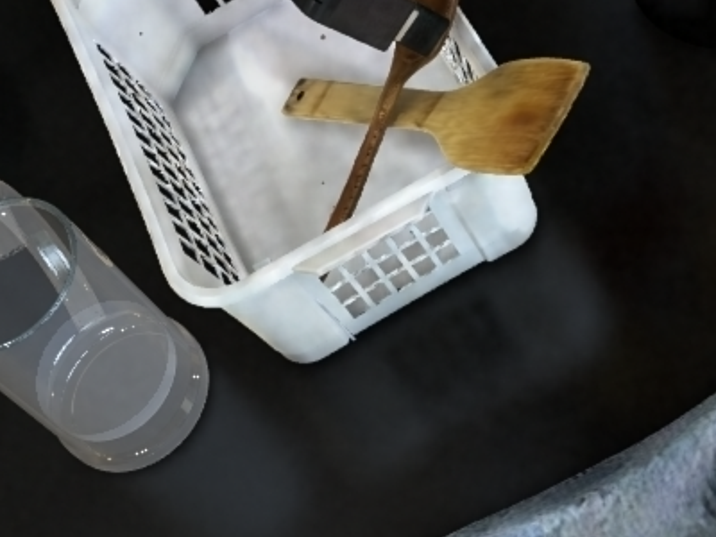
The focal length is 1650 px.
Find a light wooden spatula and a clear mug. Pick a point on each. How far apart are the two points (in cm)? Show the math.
Light wooden spatula: at (507, 122), depth ≈ 74.9 cm
Clear mug: at (81, 315), depth ≈ 80.0 cm
Difference in the image plane ≈ 22.1 cm
Depth difference = 80.0 - 74.9 = 5.1 cm
Total distance = sqrt(difference in the image plane^2 + depth difference^2) = sqrt(22.1^2 + 5.1^2) = 22.7 cm
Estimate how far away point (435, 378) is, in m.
0.868
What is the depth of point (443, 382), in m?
0.866
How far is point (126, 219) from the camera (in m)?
0.993
